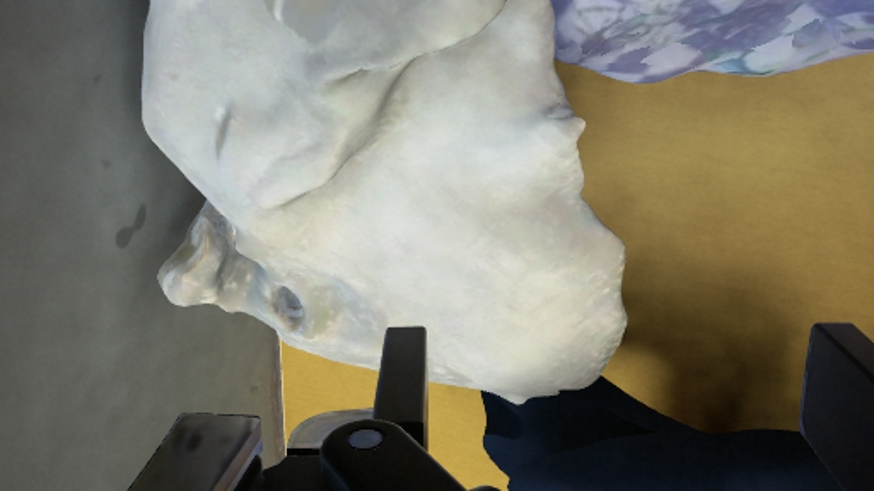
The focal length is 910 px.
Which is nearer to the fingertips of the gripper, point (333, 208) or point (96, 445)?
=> Point (333, 208)
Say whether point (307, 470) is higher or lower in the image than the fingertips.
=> Lower
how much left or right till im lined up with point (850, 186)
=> Right: 0.119 metres
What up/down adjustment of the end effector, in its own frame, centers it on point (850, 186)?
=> Down: 0.011 metres
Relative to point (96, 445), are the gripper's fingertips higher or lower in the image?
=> Higher
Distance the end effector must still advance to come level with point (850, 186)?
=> 0.170 metres
